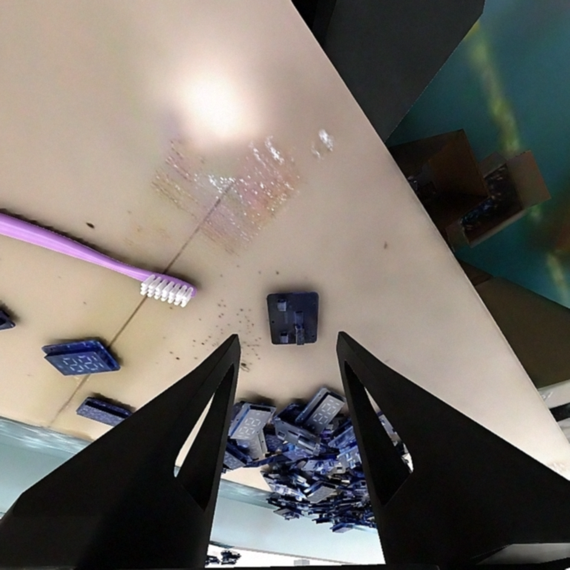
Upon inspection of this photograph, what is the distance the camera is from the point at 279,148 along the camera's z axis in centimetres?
8.8

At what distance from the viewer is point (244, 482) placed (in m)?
0.30

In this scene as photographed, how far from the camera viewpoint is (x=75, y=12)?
68 millimetres

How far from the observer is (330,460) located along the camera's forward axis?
7.61 inches

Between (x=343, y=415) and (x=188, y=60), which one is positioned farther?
(x=343, y=415)

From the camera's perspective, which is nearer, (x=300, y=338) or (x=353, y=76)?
(x=300, y=338)

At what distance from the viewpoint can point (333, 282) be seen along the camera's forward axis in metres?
0.12

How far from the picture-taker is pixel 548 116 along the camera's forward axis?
65.3 centimetres

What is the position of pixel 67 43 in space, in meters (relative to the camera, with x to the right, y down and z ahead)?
(-0.080, -0.089, 0.071)

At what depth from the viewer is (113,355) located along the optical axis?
0.15m

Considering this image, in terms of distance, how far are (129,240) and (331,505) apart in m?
0.52

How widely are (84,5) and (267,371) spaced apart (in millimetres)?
205

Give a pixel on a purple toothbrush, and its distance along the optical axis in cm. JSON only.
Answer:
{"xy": [163, 289], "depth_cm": 10.4}

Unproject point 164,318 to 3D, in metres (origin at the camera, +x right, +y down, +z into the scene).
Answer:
(-0.085, 0.024, 0.136)

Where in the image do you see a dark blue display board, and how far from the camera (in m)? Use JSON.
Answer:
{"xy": [297, 325], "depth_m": 0.132}

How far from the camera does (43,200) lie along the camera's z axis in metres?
0.10

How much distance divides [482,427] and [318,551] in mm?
1042

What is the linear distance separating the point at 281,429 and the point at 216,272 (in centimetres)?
16.5

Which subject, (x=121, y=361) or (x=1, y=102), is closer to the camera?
(x=1, y=102)
